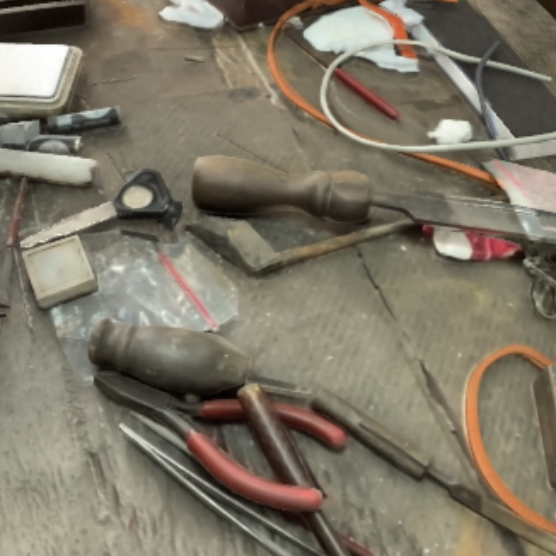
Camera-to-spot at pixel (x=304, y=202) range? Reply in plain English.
Approximately 349 millimetres.
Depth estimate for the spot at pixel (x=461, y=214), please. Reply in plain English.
Depth: 345 millimetres.
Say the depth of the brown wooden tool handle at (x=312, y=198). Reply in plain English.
345 millimetres from the camera.
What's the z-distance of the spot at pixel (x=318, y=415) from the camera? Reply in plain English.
Roughly 293 millimetres from the viewpoint.
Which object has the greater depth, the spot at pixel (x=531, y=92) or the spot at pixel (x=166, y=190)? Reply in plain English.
The spot at pixel (x=531, y=92) is deeper.
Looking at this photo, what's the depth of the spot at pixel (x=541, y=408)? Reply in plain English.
310 millimetres, roughly.
